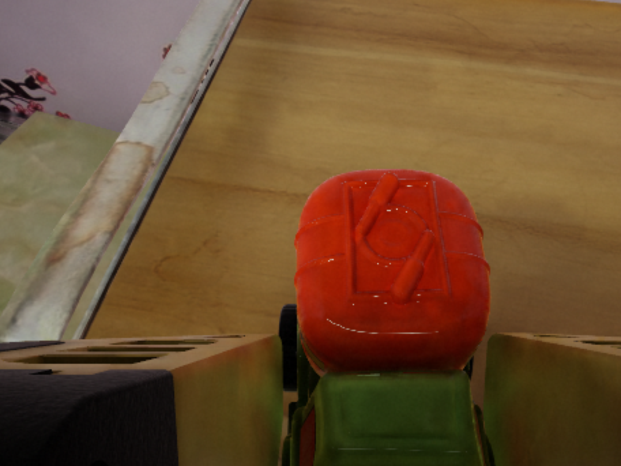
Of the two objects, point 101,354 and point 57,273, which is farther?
point 57,273

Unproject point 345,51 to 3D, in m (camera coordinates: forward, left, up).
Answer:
(0.243, -0.011, 0.060)

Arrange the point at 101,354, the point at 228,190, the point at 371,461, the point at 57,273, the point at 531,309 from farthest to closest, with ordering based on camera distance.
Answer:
the point at 228,190 → the point at 531,309 → the point at 57,273 → the point at 371,461 → the point at 101,354

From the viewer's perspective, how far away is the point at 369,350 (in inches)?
3.52

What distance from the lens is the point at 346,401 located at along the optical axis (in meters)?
0.087

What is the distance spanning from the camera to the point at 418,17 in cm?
25.9

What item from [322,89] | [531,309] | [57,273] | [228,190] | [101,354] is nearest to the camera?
[101,354]

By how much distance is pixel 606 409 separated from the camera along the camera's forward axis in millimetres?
62

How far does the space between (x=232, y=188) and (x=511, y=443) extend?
119mm

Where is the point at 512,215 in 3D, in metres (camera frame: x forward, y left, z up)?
(0.190, -0.052, 0.004)

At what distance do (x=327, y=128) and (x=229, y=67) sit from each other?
1.70 inches

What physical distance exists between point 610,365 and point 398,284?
0.032 metres

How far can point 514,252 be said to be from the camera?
0.592 feet

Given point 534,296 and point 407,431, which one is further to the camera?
point 534,296

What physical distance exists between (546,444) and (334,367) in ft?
0.090

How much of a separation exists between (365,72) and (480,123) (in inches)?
1.62

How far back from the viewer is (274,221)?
187 millimetres

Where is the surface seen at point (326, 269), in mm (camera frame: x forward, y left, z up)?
(93, -2, -4)

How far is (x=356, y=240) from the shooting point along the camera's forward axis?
95 mm

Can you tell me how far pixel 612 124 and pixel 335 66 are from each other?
87mm

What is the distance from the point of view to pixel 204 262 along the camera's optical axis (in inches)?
6.99

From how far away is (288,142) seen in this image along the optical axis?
21.0 centimetres

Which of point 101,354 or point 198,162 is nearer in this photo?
point 101,354
